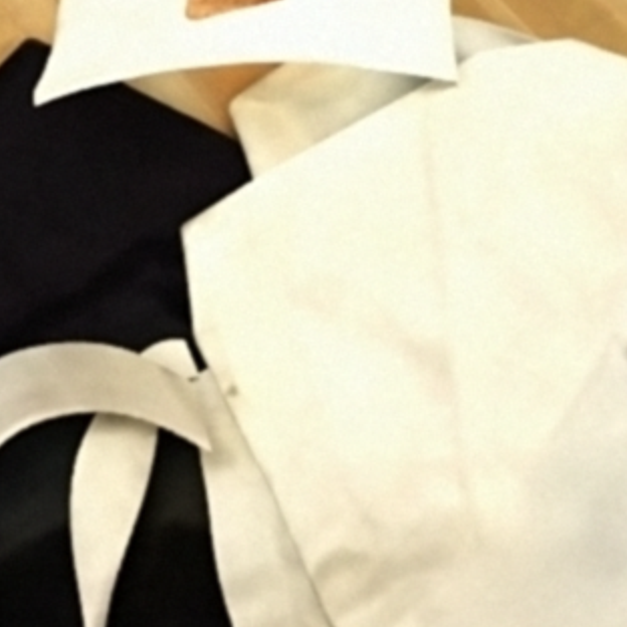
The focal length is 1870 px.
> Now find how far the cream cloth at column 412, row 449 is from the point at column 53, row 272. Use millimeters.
193 millimetres
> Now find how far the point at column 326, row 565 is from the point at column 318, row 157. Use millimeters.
197 millimetres
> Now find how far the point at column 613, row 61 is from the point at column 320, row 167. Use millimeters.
140 millimetres
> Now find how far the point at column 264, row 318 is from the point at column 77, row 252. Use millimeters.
100 millimetres
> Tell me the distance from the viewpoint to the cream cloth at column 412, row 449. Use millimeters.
731 millimetres
